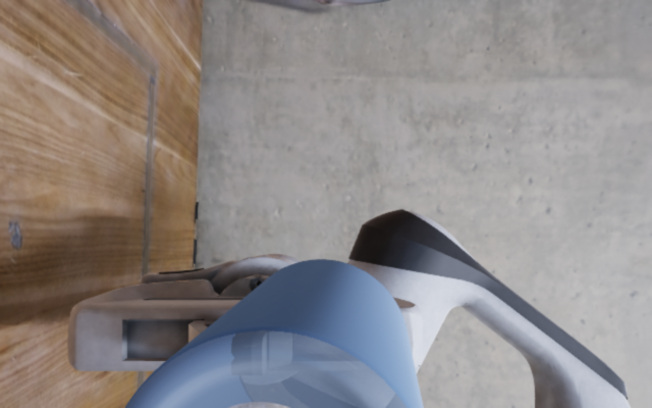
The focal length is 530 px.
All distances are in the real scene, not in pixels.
Between the spot at pixel column 217, row 186 and the spot at pixel column 525, row 160, what's the distance?
~20.6 inches

The spot at pixel column 165, row 146 — depth?
I'd say 28.9 inches.

How much deeper does the spot at pixel column 462, row 389 sit in the image than the spot at pixel column 1, row 239?
Estimated 19.0 inches.

Need depth of the spot at pixel column 234, row 106 from the camera.
Approximately 36.1 inches.

Work out how far the spot at pixel column 552, row 130 is from the camera's viewpoint.
Somewhere near 35.6 inches.

The spot at pixel column 525, row 160 — depth?
35.4 inches.

Checking: how far is the spot at pixel column 552, row 130 from the spot at pixel column 165, row 146?
Around 24.9 inches, point to point.

